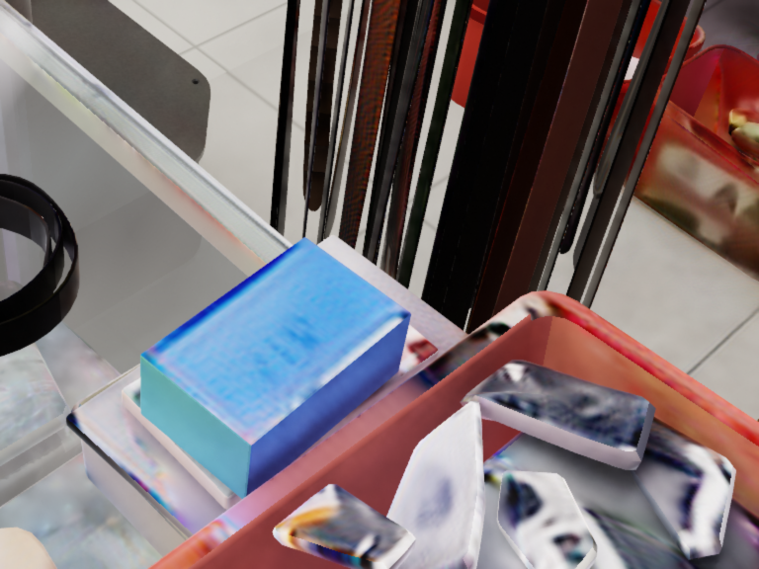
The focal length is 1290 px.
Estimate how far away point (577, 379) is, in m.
0.799
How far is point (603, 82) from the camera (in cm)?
133.5
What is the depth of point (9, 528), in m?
0.743
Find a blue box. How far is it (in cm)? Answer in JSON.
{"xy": [301, 340], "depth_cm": 76.8}
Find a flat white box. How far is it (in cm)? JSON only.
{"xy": [128, 402], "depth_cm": 79.7}
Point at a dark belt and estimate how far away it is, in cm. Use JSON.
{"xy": [17, 208], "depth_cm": 98.2}
